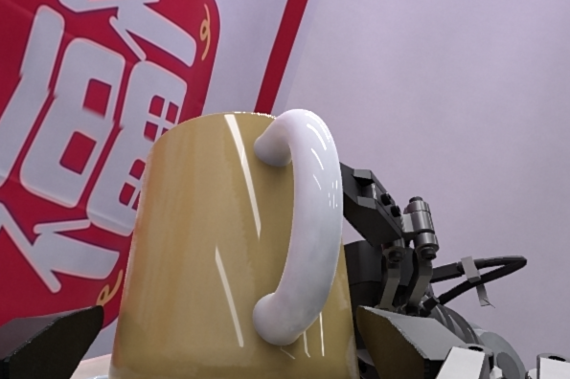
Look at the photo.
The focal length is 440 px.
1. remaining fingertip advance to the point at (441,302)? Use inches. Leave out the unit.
7.5
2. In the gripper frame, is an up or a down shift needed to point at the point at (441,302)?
down
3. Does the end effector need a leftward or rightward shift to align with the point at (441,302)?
right
